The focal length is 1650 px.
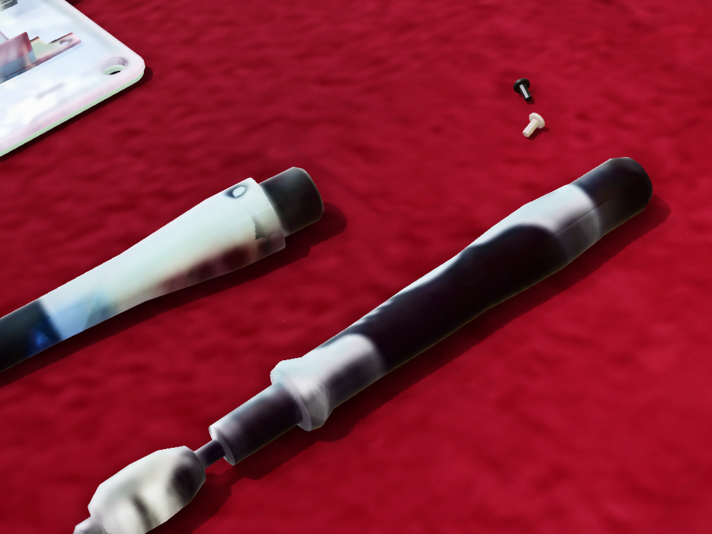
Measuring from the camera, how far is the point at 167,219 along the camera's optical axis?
395 millimetres

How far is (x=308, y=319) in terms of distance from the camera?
36.2cm

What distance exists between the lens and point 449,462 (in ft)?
1.068

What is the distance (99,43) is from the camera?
448 mm

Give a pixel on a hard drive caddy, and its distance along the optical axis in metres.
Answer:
(21,59), 0.440 metres

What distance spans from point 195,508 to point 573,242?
98mm

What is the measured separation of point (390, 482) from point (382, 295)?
0.175 ft

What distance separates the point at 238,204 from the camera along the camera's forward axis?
368 millimetres

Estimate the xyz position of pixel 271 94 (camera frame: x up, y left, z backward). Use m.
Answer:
(0.044, 0.022, -0.425)

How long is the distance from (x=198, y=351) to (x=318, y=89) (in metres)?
0.094

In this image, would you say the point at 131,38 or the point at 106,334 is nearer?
the point at 106,334

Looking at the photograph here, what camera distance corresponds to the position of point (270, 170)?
402mm

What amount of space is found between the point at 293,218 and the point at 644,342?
85mm

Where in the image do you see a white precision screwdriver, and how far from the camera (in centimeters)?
(240, 227), 36.6 centimeters

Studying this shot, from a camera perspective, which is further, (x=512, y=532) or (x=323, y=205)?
(x=323, y=205)

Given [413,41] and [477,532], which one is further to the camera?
[413,41]

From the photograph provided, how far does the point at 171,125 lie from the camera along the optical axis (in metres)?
0.422

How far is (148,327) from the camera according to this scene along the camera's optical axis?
1.207ft

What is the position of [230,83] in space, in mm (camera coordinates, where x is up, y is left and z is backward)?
(48, 33, -432)
